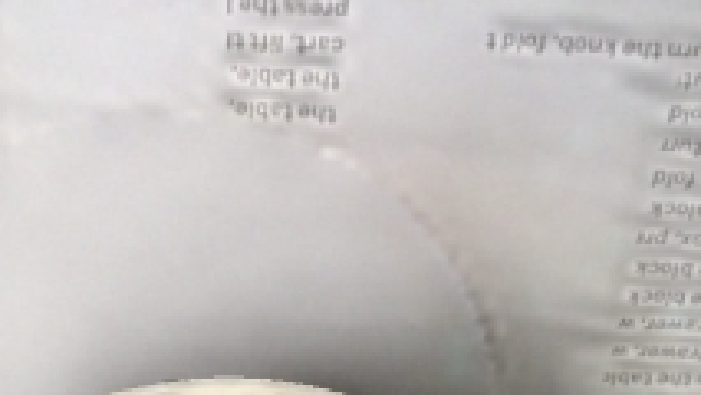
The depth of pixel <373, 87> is 13.6cm.
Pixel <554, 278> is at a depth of 14.7cm.
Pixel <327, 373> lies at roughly 14.9cm from the camera.
